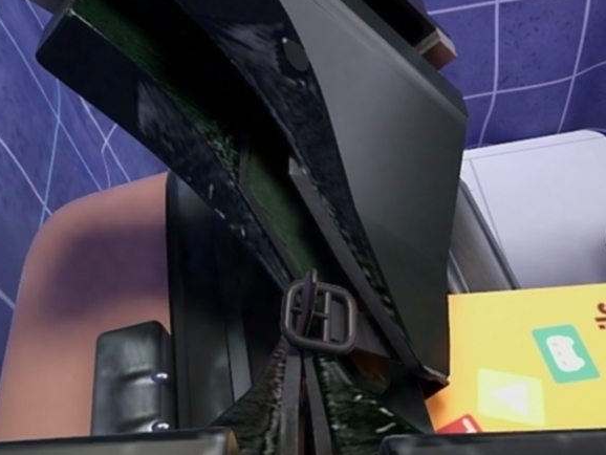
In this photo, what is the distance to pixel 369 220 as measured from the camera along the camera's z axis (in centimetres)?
12.8

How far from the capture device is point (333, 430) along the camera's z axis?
8.2cm

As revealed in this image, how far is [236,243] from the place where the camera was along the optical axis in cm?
22.3

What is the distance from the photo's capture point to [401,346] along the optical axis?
0.421 feet

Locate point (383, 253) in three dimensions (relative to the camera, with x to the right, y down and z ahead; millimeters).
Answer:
(18, 6, 128)

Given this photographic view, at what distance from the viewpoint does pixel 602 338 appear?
17.5cm

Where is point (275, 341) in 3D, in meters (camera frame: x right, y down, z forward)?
(-0.010, 0.039, 0.195)

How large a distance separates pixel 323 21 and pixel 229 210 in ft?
0.168

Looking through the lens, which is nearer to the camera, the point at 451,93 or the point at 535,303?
the point at 451,93

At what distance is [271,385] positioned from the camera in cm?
10.6

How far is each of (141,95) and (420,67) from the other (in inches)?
2.89

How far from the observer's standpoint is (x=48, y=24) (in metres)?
0.138

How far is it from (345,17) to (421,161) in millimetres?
41

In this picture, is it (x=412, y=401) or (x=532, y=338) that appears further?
(x=532, y=338)

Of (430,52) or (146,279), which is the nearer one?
(430,52)

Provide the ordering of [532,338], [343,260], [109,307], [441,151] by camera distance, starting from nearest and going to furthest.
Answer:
[343,260] < [441,151] < [532,338] < [109,307]

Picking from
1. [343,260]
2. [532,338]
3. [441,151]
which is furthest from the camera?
[532,338]

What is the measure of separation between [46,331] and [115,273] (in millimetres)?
34

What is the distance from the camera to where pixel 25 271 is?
9.76 inches

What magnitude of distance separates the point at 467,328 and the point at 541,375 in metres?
0.024

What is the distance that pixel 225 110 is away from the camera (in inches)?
6.03

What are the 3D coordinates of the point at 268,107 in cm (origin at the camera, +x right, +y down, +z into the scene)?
(-0.8, -2.8, 12.8)
